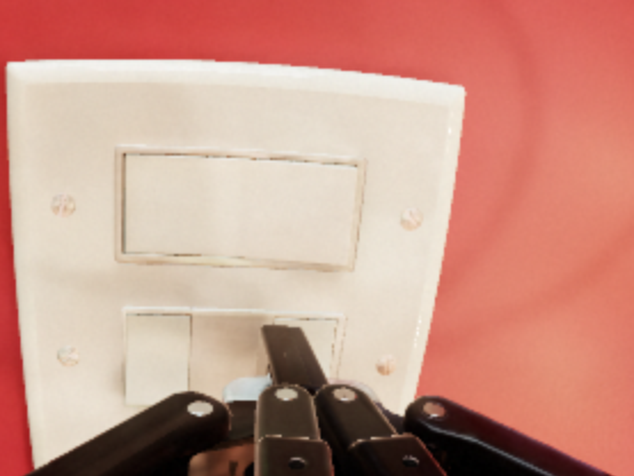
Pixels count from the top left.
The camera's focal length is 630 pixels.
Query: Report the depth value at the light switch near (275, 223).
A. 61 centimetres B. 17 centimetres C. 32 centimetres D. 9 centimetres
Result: B.
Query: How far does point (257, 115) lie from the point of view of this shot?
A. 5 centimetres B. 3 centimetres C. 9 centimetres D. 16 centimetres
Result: D.
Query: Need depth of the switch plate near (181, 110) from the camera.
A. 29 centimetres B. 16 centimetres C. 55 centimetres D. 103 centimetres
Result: B.
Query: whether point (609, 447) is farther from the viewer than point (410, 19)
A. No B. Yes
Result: B.
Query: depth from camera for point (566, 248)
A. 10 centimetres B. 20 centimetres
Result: B.
